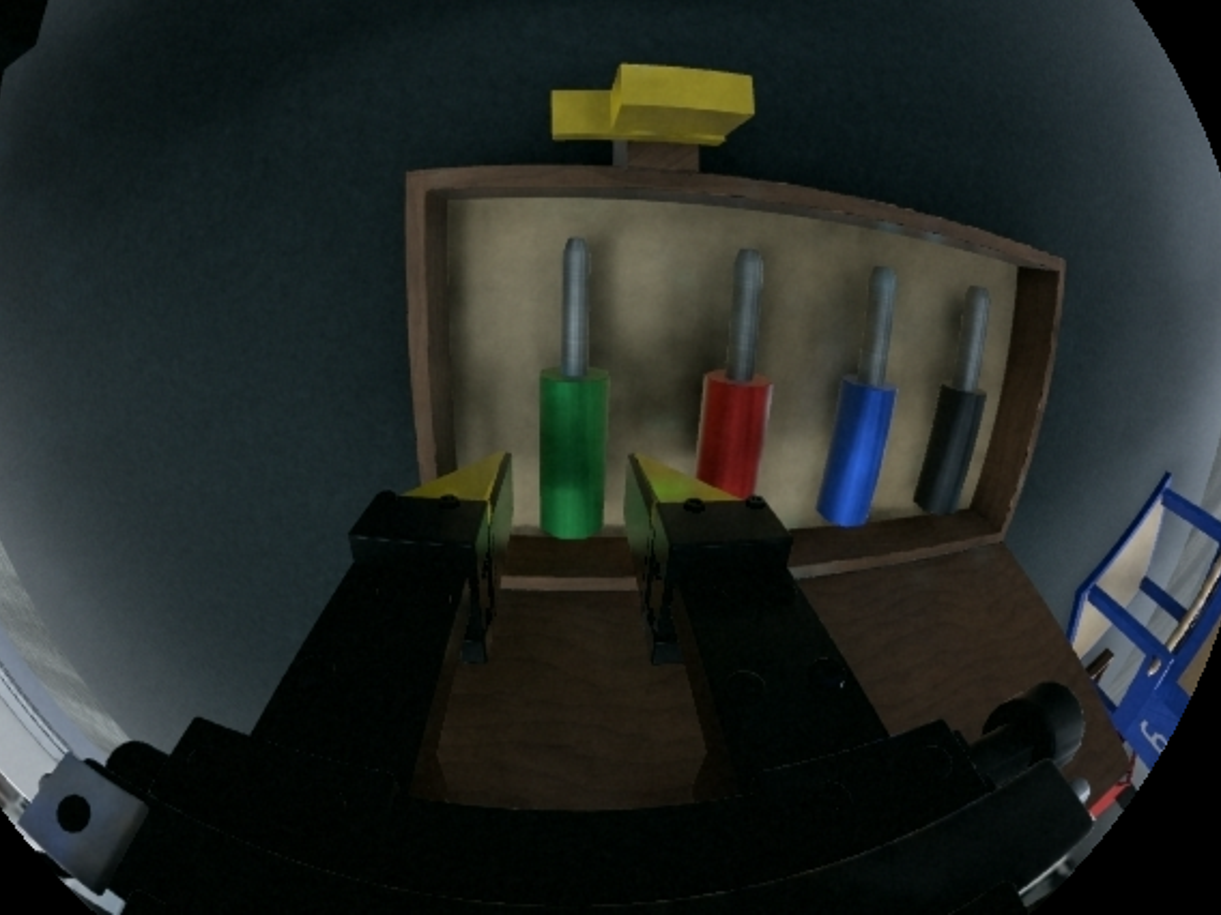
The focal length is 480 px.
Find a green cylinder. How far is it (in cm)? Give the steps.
Pixel: (585, 417)
Endpoints: (575, 238), (575, 539)
Apparent span = 539 - 238 = 301 px
Real span ≈ 7.9 cm
Distance = focal length × real span / apparent span = 480 × 7.9 / 301 = 12.6 cm
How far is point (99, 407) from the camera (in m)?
0.144
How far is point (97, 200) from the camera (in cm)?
11.8
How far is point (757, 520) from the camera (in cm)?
7.4
